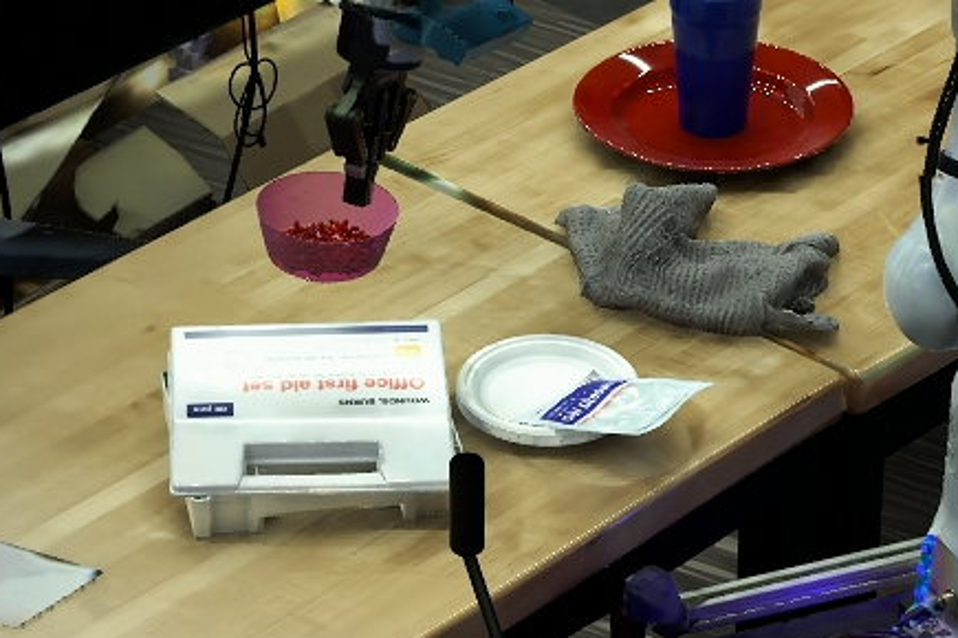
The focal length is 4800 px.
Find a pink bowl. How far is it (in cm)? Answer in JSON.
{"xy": [300, 201], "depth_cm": 404.1}
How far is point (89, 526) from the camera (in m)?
3.871
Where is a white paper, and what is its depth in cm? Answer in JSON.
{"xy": [34, 586], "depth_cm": 379.2}
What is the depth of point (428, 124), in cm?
445.7
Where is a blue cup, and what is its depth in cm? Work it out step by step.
Position in the image: (714, 45)
Opposite edges: (673, 69), (752, 69)
Apparent span = 752 − 673 = 79 px
Actual span ≈ 7.2 cm
Depth = focal length × actual span ÷ apparent span = 4800 × 7.2 ÷ 79 = 437.5 cm
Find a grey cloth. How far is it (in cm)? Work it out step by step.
Position in the image: (644, 269)
Opposite edges: (566, 241), (828, 272)
Apparent span = √((828 − 566)² + (272 − 241)²) = 264 px
Actual span ≈ 23.6 cm
Depth = focal length × actual span ÷ apparent span = 4800 × 23.6 ÷ 264 = 429.1 cm
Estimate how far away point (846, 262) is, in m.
4.259
